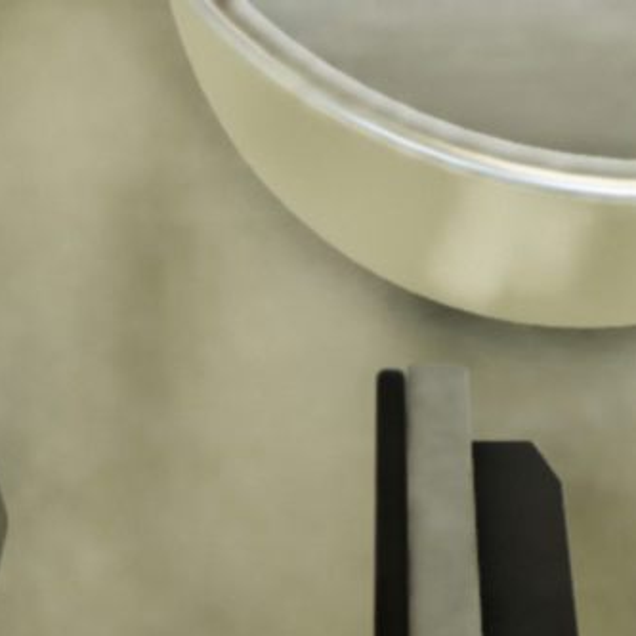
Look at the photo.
1. How far across, left or right, is the spot at pixel 594,596 from the jaws, in meters?
right by 0.051
2. What's the lateral misalignment of the spot at pixel 295,447 relative to the jaws, in meters?
right by 0.002
3. Give me the range from the camera to the spot at pixel 295,447. (Unit: meters)
0.235
4. Straight-line distance, gripper fingertips to the spot at pixel 251,180, in meters?
0.131
5. Along the approach direction, how far must the gripper still advance to reach the spot at pixel 594,596, in meters?
0.052
